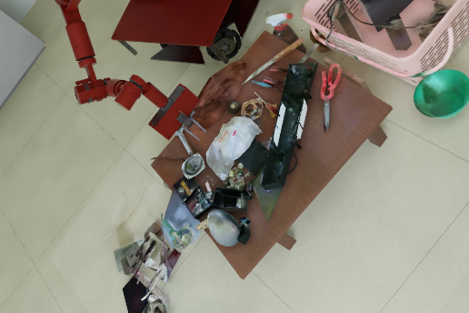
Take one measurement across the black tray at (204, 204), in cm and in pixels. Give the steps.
Actual size ≈ 8.3 cm
Edges: (182, 203), (202, 188)
Size in the image = √((202 - 182)² + (203 - 188)²) = 25 px
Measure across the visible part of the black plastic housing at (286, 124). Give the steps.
Actual size ≈ 8.6 cm
Edges: (275, 122), (301, 128)
Size in the image = √((301 - 275)² + (128 - 122)²) = 27 px
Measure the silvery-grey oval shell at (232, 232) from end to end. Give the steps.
Actual size ≈ 14.4 cm
Edges: (207, 218), (247, 241)
Size in the image = √((247 - 207)² + (241 - 218)²) = 46 px
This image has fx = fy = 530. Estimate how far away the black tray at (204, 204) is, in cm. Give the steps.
Distance = focal length · actual size / size in the image = 530 · 8.3 / 25 = 176.0 cm
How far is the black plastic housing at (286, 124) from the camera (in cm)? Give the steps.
Distance = focal length · actual size / size in the image = 530 · 8.6 / 27 = 168.8 cm
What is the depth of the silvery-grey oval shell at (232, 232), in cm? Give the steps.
Distance = focal length · actual size / size in the image = 530 · 14.4 / 46 = 165.9 cm
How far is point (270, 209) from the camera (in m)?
1.597
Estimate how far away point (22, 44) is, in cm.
291.4
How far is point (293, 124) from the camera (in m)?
1.664
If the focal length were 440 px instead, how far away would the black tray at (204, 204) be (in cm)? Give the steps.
Distance = focal length · actual size / size in the image = 440 · 8.3 / 25 = 146.1 cm
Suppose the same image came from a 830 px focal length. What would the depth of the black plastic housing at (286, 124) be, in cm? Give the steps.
Distance = focal length · actual size / size in the image = 830 · 8.6 / 27 = 264.4 cm
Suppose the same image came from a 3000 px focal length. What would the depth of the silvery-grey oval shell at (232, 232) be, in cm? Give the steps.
Distance = focal length · actual size / size in the image = 3000 · 14.4 / 46 = 939.1 cm
